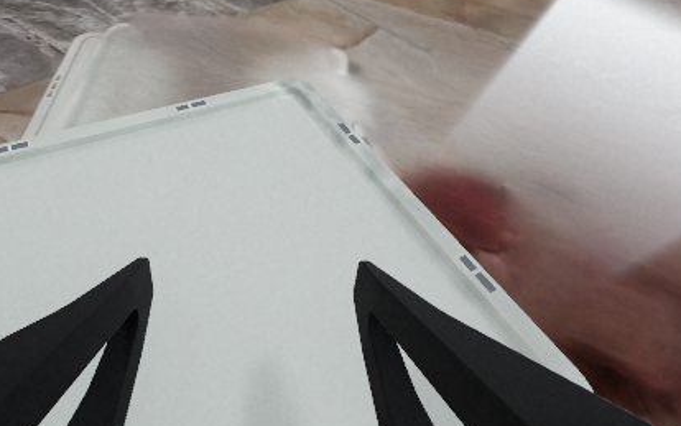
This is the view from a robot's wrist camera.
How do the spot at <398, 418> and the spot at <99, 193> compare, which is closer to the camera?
The spot at <398, 418>.
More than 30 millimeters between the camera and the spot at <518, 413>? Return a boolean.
True
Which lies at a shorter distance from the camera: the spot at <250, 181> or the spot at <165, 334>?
The spot at <165, 334>.
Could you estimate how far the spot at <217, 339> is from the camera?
Approximately 167 millimeters.
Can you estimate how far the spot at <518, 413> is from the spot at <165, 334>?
Approximately 149 millimeters.
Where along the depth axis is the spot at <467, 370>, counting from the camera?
Approximately 66 millimeters.
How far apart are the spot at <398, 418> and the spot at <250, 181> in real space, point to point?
Approximately 161 millimeters.
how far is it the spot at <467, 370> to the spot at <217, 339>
Approximately 131 millimeters.
